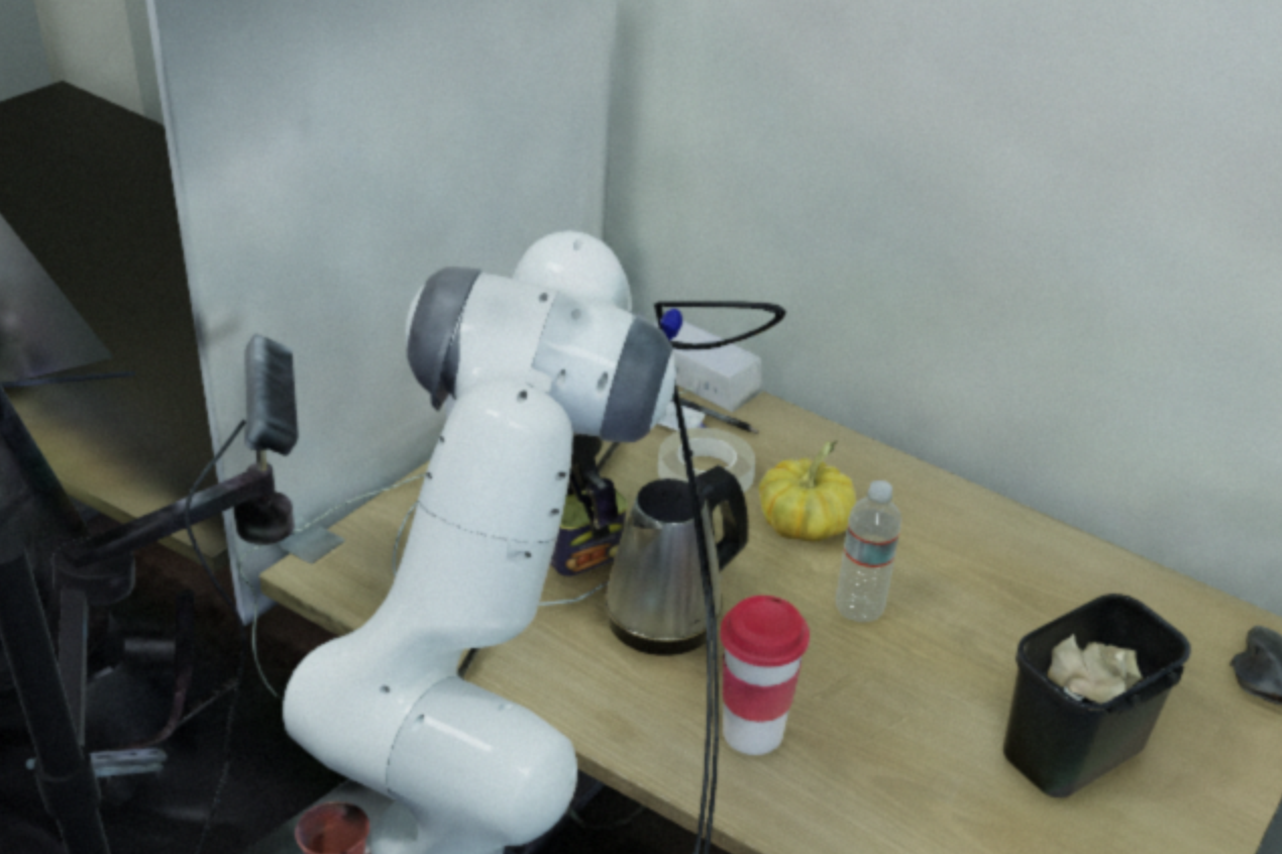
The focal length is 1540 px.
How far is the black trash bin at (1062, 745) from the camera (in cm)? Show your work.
True size ≈ 24.2 cm
Edge pixels: (1035, 785), (1132, 597)
Size in pixels = sqrt((1132 - 1035)^2 + (785 - 597)^2) = 212 px
Depth = focal length * true size / size in pixels = 1540 * 24.2 / 212 = 175.8 cm
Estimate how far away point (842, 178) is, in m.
2.141
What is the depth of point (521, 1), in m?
1.876
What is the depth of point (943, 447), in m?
2.296
